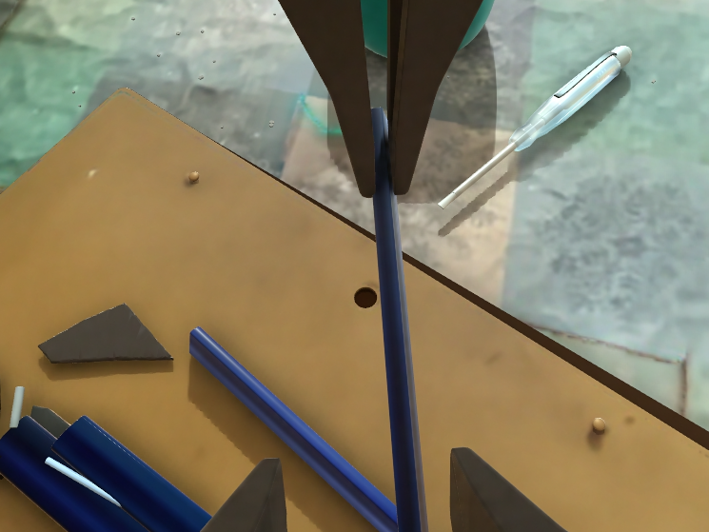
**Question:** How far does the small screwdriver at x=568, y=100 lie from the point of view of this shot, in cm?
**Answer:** 30.0 centimeters

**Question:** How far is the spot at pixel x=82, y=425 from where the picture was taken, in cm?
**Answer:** 21.7 centimeters

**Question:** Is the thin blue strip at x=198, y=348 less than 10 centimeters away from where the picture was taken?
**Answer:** No

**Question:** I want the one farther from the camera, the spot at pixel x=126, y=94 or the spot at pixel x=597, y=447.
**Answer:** The spot at pixel x=126, y=94

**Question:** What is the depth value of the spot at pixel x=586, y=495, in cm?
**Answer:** 21.3 centimeters

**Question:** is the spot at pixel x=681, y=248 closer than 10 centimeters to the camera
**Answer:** No

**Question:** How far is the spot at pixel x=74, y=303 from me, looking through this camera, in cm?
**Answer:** 24.9 centimeters

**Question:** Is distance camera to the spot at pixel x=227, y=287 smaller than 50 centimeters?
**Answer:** Yes

